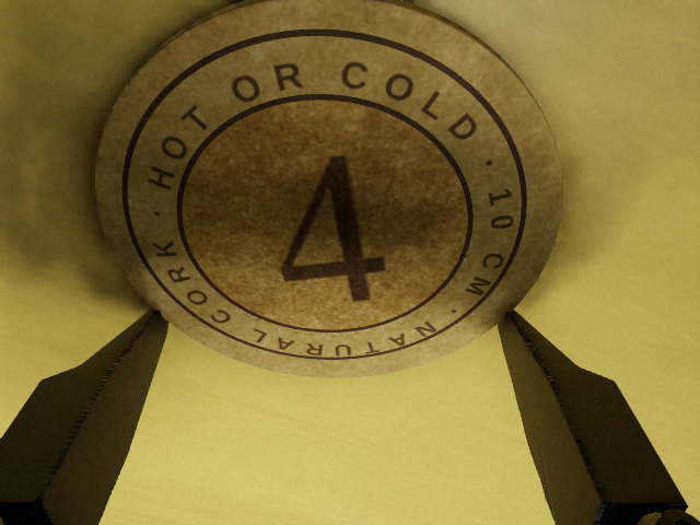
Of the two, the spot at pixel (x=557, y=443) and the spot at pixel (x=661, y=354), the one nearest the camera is the spot at pixel (x=557, y=443).
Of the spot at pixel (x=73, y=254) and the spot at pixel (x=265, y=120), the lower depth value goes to the spot at pixel (x=265, y=120).
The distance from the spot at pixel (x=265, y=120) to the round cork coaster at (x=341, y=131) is 1.4 cm.
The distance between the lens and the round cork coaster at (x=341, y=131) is 9.8 cm.
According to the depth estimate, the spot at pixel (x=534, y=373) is 10.9 cm from the camera.
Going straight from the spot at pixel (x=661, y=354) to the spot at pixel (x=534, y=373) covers 6.3 cm.
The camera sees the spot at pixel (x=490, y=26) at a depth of 9.0 cm.
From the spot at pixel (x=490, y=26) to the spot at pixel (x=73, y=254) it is 10.4 cm.
